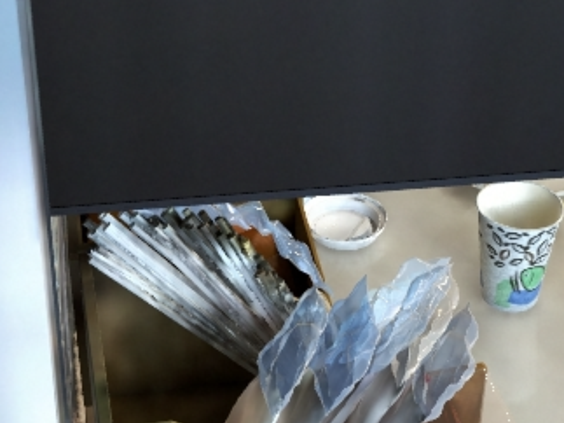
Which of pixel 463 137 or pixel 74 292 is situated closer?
pixel 463 137

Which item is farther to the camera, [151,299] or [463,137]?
[151,299]

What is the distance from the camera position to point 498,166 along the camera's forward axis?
22.86 inches

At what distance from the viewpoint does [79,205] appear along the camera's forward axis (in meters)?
0.562

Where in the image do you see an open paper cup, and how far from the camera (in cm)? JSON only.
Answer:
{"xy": [519, 214], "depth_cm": 147.7}

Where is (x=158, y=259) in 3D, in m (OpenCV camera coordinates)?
(-0.075, 0.029, 0.888)

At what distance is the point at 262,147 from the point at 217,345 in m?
0.368

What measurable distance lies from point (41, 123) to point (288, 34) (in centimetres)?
9.5

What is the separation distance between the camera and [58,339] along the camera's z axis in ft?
1.926

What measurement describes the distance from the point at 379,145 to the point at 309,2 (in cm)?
7.1

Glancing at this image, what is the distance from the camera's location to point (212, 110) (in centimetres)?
54.6

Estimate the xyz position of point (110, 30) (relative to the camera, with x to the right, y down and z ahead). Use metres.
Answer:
(-0.061, -0.065, 0.520)

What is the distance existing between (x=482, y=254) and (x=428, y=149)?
891 mm

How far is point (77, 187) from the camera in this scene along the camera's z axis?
55.7 cm

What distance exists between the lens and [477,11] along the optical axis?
1.763ft

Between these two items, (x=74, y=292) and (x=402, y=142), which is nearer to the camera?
(x=402, y=142)

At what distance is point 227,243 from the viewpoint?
2.856ft

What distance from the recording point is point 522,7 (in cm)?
53.9
